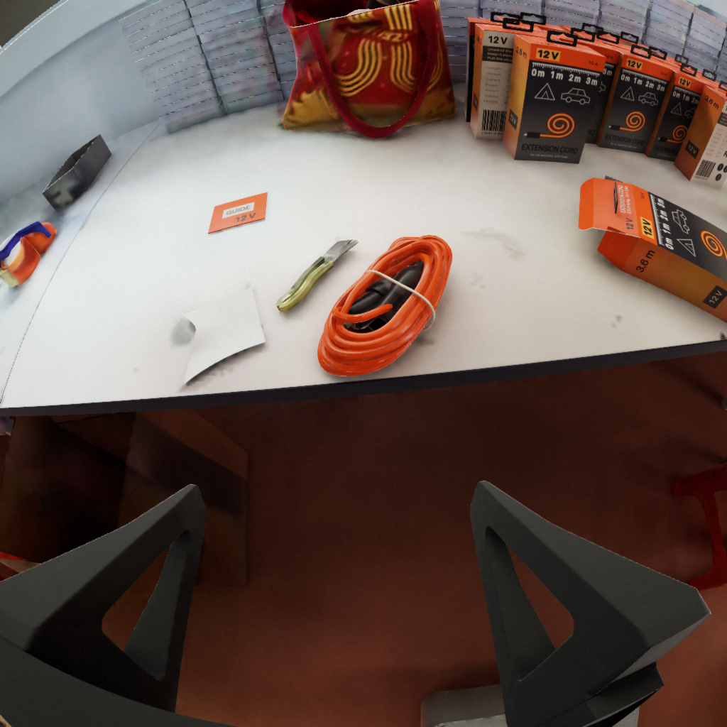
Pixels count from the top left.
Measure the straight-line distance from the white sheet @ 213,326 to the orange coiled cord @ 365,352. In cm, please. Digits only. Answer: 15.9
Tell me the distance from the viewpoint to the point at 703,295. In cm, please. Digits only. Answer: 26.6
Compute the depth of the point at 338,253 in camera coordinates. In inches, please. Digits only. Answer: 13.5
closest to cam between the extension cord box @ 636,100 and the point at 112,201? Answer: extension cord box @ 636,100
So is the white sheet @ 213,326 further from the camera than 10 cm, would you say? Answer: Yes
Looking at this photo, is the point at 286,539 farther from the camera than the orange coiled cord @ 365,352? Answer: Yes
